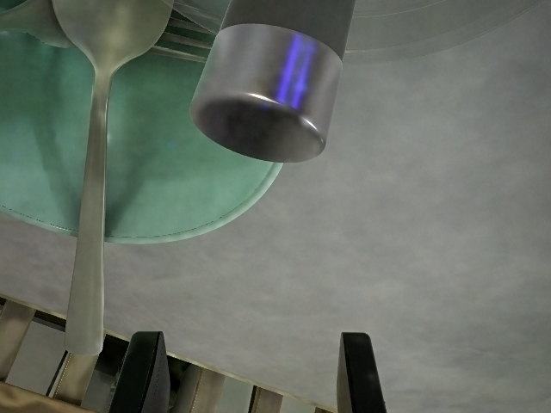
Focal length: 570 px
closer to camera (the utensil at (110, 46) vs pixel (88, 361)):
The utensil at (110, 46).
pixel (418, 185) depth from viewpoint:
28 centimetres.
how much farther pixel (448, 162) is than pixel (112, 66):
7 centimetres.
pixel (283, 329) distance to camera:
40 centimetres.
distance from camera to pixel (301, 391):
47 centimetres.
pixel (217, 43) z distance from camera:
6 centimetres.
